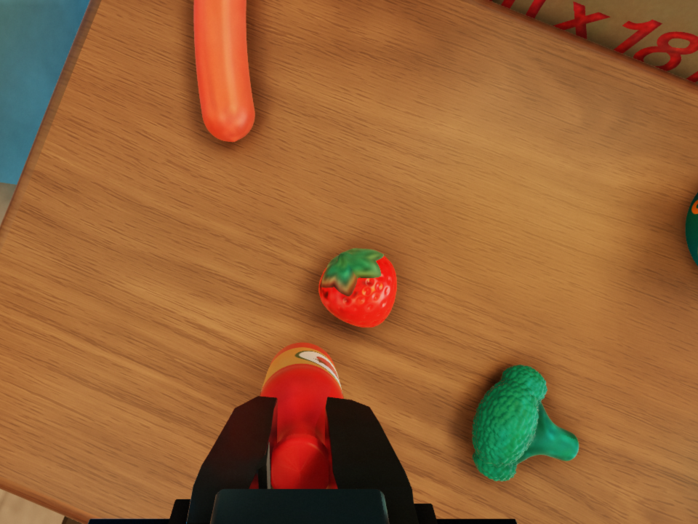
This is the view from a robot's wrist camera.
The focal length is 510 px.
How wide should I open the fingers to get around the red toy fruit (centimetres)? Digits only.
4
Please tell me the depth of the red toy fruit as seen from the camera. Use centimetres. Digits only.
23
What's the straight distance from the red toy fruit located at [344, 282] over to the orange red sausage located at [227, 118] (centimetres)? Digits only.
10
